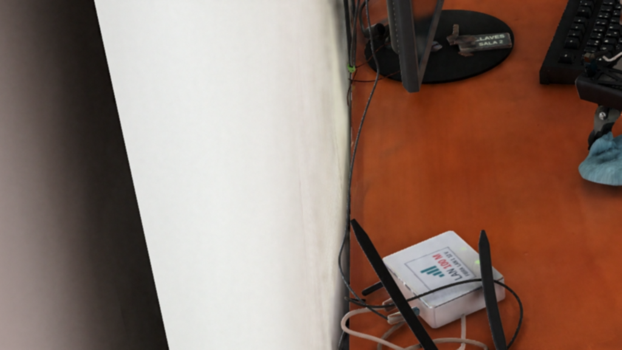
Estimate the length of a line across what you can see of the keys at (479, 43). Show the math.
Real size: about 7.9 cm
Edge pixels: (446, 38), (504, 47)
Size in pixels = sqrt((504 - 446)^2 + (47 - 38)^2) = 59 px
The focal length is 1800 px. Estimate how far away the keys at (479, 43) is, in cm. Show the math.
Distance = focal length * real size / size in pixels = 1800 * 7.9 / 59 = 241.0 cm
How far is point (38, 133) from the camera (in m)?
1.02
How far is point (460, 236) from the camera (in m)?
2.04
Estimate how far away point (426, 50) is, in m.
2.26
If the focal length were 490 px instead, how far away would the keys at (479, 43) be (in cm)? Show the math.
Distance = focal length * real size / size in pixels = 490 * 7.9 / 59 = 65.6 cm
